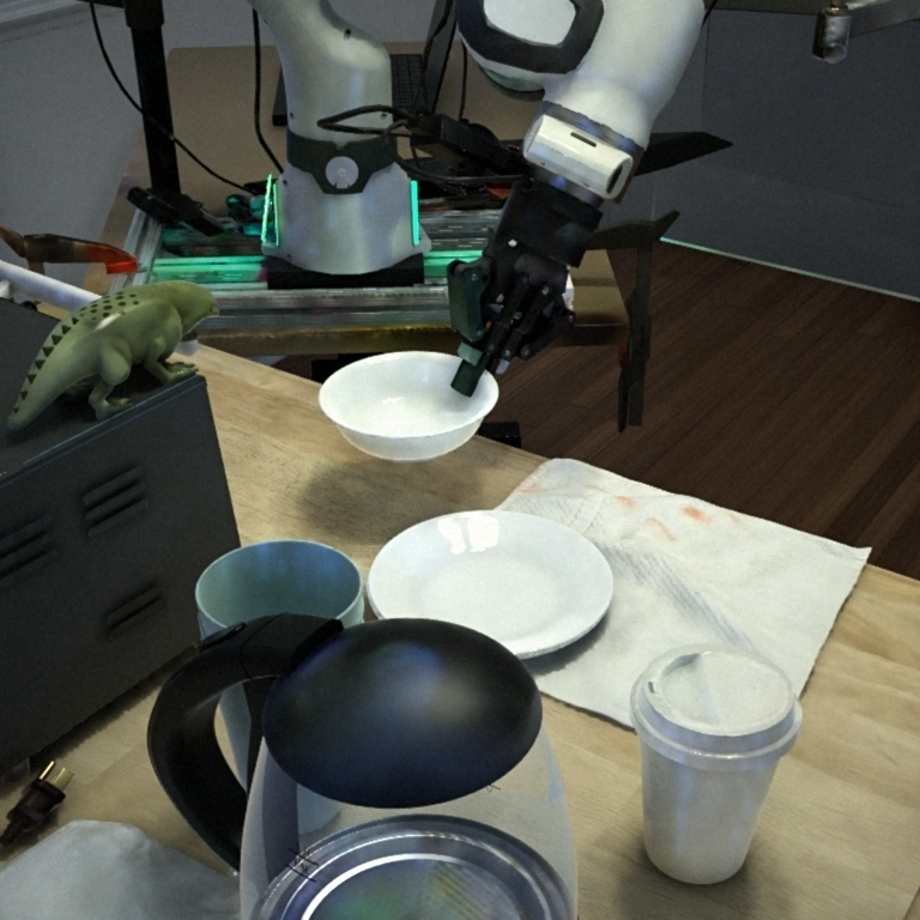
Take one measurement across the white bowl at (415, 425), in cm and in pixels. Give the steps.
Physical span ≈ 13.1 cm
Edges: (320, 406), (493, 406)
Span in the image = 493 - 320 = 173 px
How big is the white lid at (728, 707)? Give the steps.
Physical span ≈ 9.1 cm
Edges: (630, 707), (801, 707)
Span in the image = 801 - 630 = 171 px
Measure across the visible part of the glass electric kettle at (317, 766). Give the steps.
Physical span ≈ 20.4 cm
Edges: (152, 766), (559, 766)
Span in the image = 559 - 152 = 407 px
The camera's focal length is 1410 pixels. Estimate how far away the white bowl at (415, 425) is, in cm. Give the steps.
Distance = focal length · physical span / span in the image = 1410 · 13.1 / 173 = 106.8 cm
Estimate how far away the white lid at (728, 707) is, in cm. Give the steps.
Distance = focal length · physical span / span in the image = 1410 · 9.1 / 171 = 75.0 cm
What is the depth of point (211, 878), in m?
0.79
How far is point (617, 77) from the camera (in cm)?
103.0
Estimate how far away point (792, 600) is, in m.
1.00
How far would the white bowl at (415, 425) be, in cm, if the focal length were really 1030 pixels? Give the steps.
Distance = focal length · physical span / span in the image = 1030 · 13.1 / 173 = 78.0 cm
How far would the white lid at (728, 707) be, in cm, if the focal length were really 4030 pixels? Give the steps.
Distance = focal length · physical span / span in the image = 4030 · 9.1 / 171 = 214.5 cm
